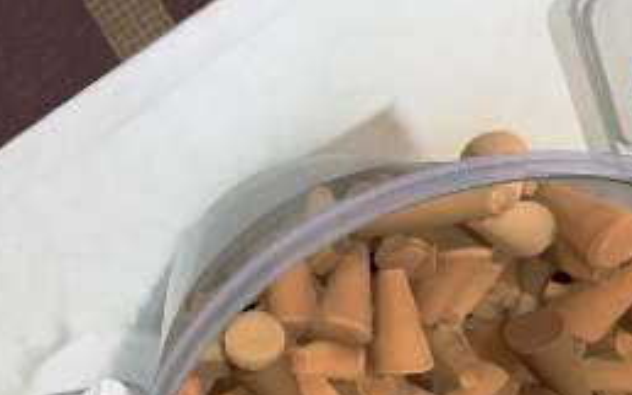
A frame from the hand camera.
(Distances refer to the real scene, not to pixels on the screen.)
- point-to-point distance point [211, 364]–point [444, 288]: 2.8 inches
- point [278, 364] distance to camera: 6.6 inches
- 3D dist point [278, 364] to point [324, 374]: 0.6 inches
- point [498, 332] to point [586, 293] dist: 1.0 inches
